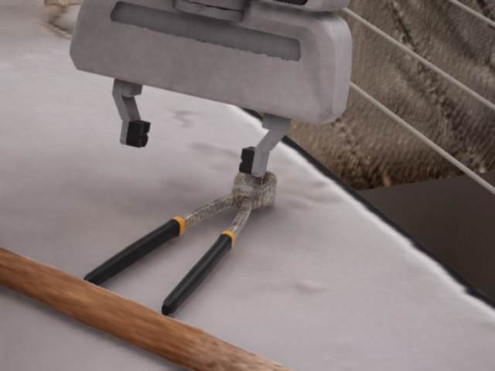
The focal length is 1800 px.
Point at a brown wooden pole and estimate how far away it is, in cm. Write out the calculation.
Pixel: (42, 284)
Endpoints: (133, 344), (148, 307)
Size in pixels = sqrt((148 - 133)^2 + (344 - 307)^2) = 40 px
True size ≈ 2.5 cm
Depth = focal length * true size / size in pixels = 1800 * 2.5 / 40 = 112.5 cm
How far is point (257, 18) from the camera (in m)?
1.219
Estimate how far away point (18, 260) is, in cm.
115.4
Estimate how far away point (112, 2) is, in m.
1.265
